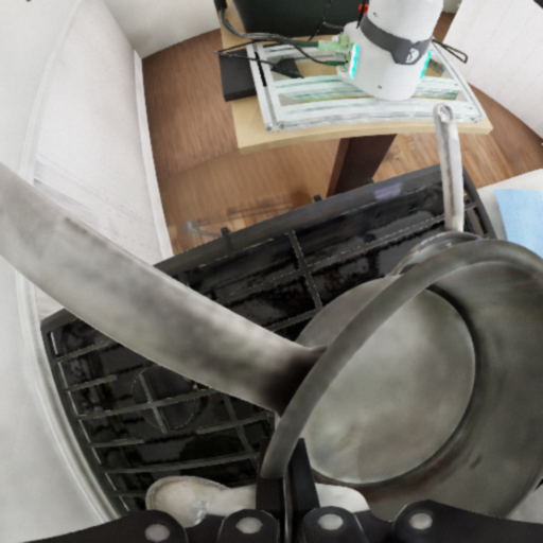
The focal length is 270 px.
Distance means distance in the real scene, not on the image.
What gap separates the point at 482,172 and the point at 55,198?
2.094 meters

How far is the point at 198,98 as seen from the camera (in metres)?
1.462

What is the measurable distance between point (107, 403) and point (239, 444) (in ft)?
0.807

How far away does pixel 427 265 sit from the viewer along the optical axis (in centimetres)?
6.2

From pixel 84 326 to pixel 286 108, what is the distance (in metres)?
0.529

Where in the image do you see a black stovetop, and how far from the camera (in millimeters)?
(381, 192), 321 millimeters

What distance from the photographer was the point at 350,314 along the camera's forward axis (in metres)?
0.089

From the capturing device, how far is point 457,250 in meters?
0.062

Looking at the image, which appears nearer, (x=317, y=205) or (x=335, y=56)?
(x=317, y=205)

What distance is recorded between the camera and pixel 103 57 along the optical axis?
92.8 centimetres

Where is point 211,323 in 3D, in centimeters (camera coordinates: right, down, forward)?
(-1.5, 1.3, 6.5)

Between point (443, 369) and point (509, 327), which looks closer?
point (509, 327)

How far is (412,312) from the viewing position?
0.456 feet

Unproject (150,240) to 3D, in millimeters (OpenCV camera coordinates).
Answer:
(-547, -141, 1121)

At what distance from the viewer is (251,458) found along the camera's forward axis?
291 millimetres

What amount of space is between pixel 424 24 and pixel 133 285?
470mm

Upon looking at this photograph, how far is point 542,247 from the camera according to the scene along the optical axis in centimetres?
28.3

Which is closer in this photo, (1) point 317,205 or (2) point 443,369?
(2) point 443,369
